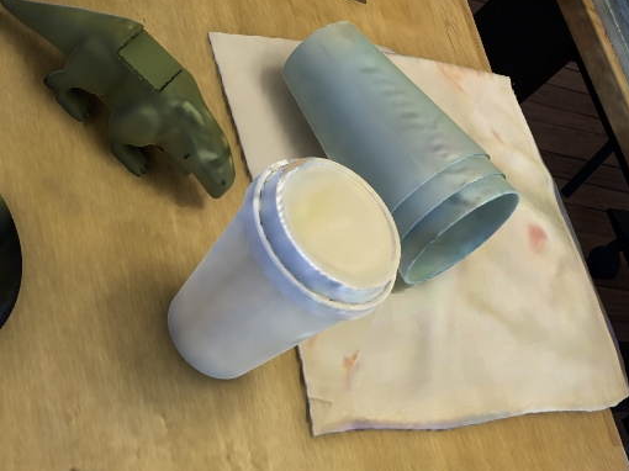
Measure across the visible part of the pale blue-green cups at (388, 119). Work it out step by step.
True span ≈ 17.1 cm
Opposite edges: (330, 24), (471, 252)
Apparent span = √((471 − 330)² + (252 − 24)²) = 268 px
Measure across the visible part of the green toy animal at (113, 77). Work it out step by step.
True span ≈ 15.0 cm
Opposite edges: (37, 1), (227, 191)
Apparent span = √((227 − 37)² + (191 − 1)²) = 269 px
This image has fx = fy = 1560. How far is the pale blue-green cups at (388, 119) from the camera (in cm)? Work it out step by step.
Distance from the camera = focal length × true span ÷ apparent span = 1560 × 17.1 ÷ 268 = 99.5 cm
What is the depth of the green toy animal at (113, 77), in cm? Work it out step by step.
Distance from the camera = focal length × true span ÷ apparent span = 1560 × 15.0 ÷ 269 = 87.0 cm
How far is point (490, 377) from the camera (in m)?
0.978
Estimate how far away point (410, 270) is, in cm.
97.4
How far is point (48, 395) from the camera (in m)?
0.767
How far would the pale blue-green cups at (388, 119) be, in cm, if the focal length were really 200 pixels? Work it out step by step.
Distance from the camera = focal length × true span ÷ apparent span = 200 × 17.1 ÷ 268 = 12.8 cm
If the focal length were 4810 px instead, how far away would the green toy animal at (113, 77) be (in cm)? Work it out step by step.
Distance from the camera = focal length × true span ÷ apparent span = 4810 × 15.0 ÷ 269 = 268.2 cm
